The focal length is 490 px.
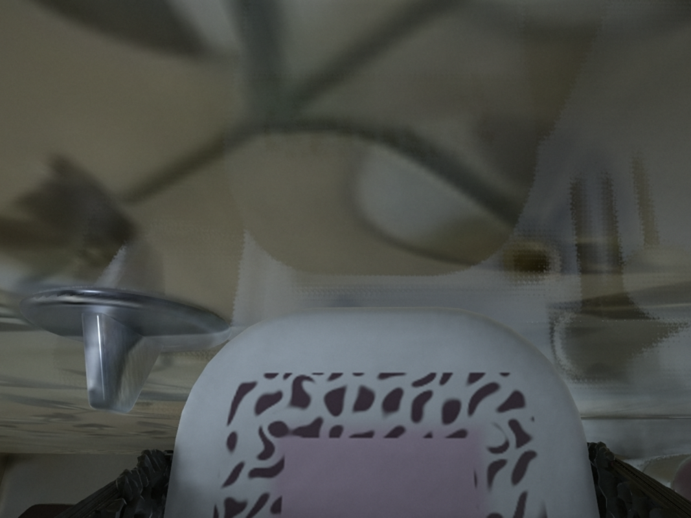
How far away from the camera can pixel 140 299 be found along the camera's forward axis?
125mm

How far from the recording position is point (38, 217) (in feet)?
0.29

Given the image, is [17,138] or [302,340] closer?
[17,138]

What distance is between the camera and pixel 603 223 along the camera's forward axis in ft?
0.27

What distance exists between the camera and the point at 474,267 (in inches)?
4.04

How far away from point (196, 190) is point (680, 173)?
0.07 meters

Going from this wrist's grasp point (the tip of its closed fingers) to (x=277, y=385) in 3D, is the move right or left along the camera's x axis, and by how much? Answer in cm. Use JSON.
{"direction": "left", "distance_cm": 1.9}

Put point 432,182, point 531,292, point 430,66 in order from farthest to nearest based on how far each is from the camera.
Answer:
point 531,292 > point 432,182 > point 430,66

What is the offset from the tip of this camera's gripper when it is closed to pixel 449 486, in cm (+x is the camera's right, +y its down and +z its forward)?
(1.1, -0.5, -1.6)

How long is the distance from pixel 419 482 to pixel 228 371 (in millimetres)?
39

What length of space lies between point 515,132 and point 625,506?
0.06 meters

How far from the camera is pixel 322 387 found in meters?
0.09

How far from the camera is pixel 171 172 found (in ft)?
0.24

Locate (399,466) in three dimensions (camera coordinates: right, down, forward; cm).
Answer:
(0.9, 3.5, 8.1)

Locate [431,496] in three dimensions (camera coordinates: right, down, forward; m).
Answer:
(0.014, 0.039, 0.079)

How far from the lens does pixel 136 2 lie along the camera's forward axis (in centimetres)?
4.7

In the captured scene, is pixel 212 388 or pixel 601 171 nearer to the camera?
pixel 601 171

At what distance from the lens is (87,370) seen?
0.433 feet

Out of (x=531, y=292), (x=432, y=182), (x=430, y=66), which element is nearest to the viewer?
(x=430, y=66)

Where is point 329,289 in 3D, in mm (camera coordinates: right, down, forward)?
(-4, 7, 117)

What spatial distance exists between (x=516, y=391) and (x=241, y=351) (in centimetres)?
5.1

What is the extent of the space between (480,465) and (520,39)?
0.07 meters

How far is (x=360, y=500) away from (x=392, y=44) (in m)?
0.07

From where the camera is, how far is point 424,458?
8.2cm

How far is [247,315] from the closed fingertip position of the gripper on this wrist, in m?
0.06

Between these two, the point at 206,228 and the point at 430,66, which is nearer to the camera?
the point at 430,66

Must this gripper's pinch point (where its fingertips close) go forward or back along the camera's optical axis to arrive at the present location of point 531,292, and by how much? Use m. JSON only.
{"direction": "forward", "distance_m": 0.020}
